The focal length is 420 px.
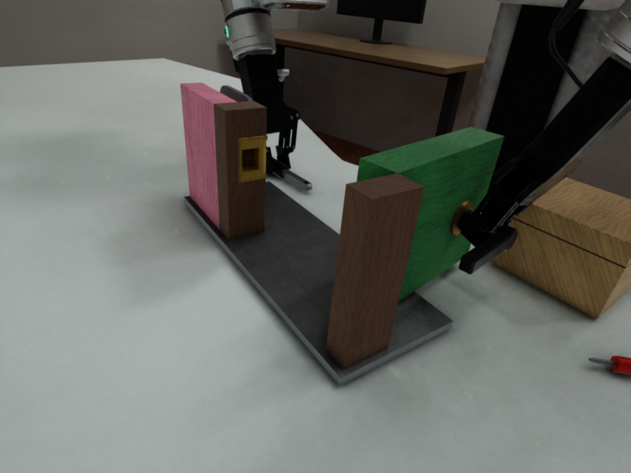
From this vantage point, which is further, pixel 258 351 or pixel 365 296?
pixel 258 351

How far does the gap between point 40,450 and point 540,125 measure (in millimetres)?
751

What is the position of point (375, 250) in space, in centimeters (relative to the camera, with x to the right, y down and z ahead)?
(3.3, 0.7, 22.6)

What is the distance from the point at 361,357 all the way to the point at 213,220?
0.218m

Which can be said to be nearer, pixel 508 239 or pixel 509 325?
pixel 508 239

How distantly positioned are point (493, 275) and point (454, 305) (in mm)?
70

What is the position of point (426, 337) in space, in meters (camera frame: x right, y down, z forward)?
(0.081, 0.073, 0.302)

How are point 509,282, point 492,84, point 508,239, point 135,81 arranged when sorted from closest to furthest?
point 508,239 → point 509,282 → point 492,84 → point 135,81

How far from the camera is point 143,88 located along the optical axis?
939 millimetres

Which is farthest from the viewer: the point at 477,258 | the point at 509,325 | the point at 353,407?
the point at 509,325

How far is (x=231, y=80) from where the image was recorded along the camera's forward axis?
110.4 cm

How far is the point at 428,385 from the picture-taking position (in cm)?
27.3

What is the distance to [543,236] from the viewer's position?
0.360 meters

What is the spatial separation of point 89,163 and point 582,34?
0.720 m

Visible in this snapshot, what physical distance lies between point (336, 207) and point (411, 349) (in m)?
0.227

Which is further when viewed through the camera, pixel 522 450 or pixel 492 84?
pixel 492 84

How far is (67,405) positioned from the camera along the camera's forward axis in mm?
241

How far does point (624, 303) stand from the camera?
368mm

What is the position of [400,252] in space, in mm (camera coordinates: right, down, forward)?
(49, 9, 240)

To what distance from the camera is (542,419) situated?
10.12 inches

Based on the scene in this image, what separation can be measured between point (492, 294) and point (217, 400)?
24.7 centimetres

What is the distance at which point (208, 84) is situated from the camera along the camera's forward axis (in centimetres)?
103.8

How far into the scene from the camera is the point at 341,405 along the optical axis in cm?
25.5
